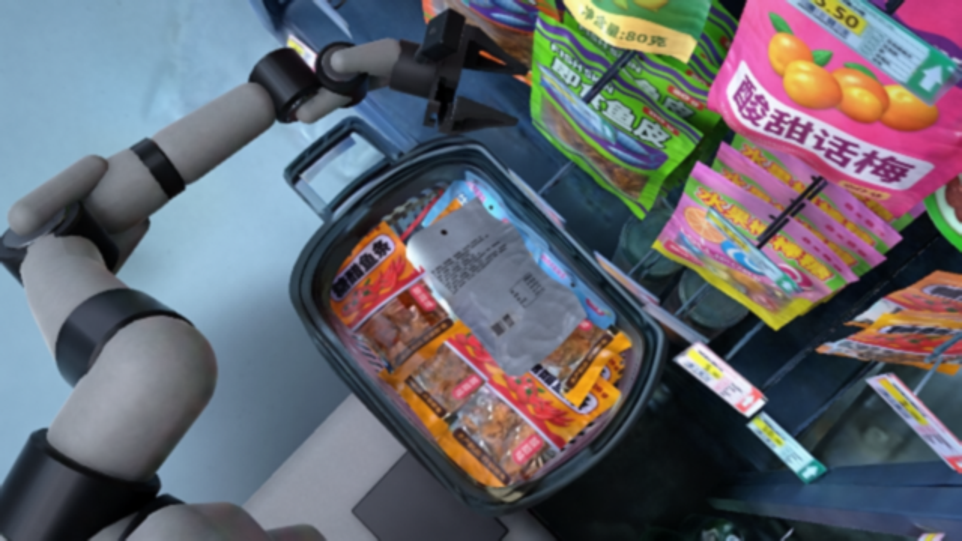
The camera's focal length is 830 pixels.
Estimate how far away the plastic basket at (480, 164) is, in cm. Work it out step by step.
Physical size ≈ 60.4 cm
Edges: (305, 149), (602, 458)
Size in the image = √((602 - 305)² + (458 - 149)²) = 429 px
Distance from the camera = focal length · physical size / size in the image = 830 · 60.4 / 429 = 116.9 cm
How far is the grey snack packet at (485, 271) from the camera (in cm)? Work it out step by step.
Physical size ≈ 26.5 cm
Edges: (440, 218), (554, 351)
Size in the image = √((554 - 440)² + (351 - 218)²) = 175 px
Distance from the camera = focal length · physical size / size in the image = 830 · 26.5 / 175 = 125.7 cm
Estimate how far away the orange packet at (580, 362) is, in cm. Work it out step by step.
Physical size ≈ 11.8 cm
Edges: (560, 383), (616, 327)
Size in the image = √((616 - 560)² + (383 - 327)²) = 79 px
Distance from the camera = focal length · physical size / size in the image = 830 · 11.8 / 79 = 124.0 cm
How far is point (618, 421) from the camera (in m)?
1.091
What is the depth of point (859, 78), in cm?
52.4
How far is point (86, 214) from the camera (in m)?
0.762
